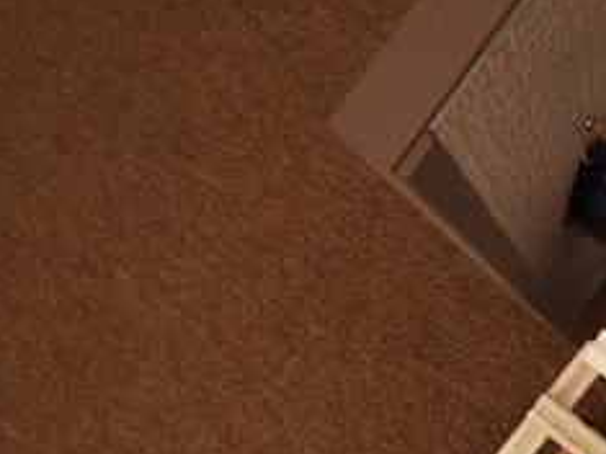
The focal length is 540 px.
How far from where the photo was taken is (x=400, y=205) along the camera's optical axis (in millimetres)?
957

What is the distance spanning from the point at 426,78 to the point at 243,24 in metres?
1.046

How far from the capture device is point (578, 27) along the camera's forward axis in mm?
219

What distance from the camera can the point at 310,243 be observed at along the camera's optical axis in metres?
1.022

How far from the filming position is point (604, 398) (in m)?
0.710

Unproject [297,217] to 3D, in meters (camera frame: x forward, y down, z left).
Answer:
(1.046, -0.009, -0.012)

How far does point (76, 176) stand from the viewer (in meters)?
1.289

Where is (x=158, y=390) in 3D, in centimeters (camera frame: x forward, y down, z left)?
(109.9, 30.4, 23.2)

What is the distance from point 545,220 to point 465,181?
137mm

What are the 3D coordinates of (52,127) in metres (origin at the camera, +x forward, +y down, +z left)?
(1.341, -0.161, 0.415)

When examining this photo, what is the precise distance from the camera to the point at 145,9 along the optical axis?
1.301 m

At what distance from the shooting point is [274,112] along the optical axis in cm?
111.7

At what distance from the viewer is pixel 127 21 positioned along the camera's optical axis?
4.310 feet

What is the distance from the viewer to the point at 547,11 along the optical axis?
19.8 centimetres

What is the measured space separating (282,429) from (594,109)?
2.701 ft
